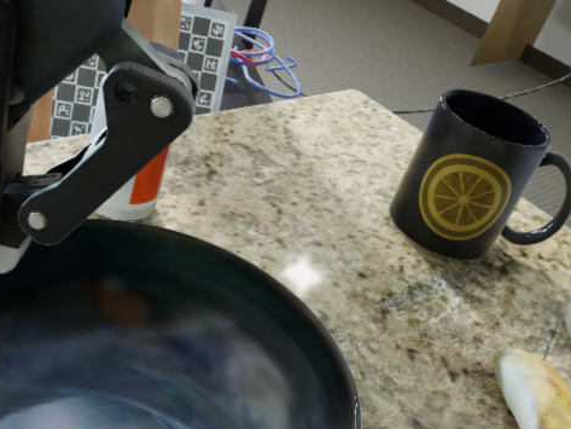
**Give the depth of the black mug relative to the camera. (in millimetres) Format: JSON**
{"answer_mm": 541}

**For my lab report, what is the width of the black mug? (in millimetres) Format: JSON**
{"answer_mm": 123}

